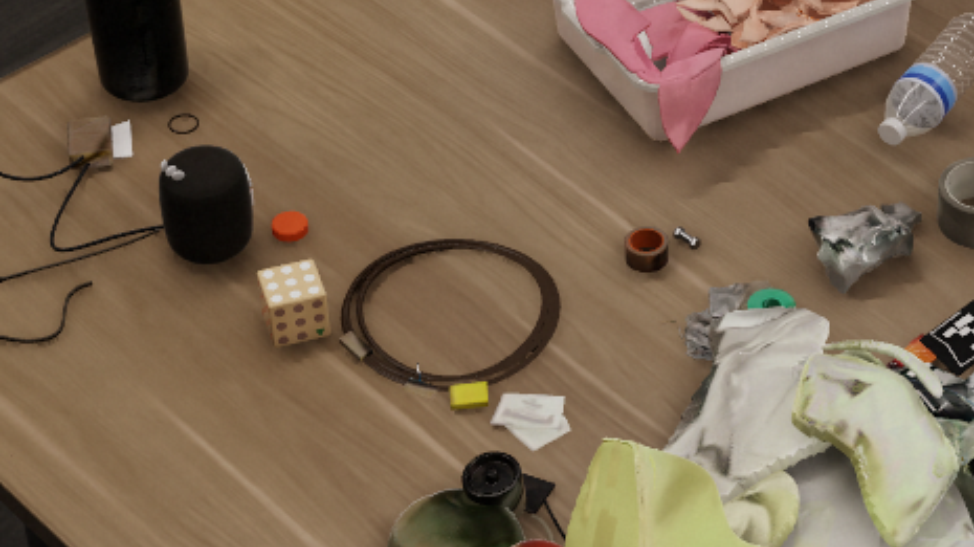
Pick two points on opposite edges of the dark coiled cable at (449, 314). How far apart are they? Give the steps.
True size: about 22.5 cm
Edges: (339, 339), (556, 291)
Apparent size = sqrt((556 - 339)^2 + (339 - 291)^2) = 222 px
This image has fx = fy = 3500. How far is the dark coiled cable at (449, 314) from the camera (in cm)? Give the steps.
Depth = focal length * true size / apparent size = 3500 * 22.5 / 222 = 354.7 cm
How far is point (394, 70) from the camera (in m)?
3.790
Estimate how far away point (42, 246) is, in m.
3.586
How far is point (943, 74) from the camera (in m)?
3.673
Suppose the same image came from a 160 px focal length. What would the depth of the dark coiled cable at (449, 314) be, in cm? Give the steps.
Depth = focal length * true size / apparent size = 160 * 22.5 / 222 = 16.2 cm
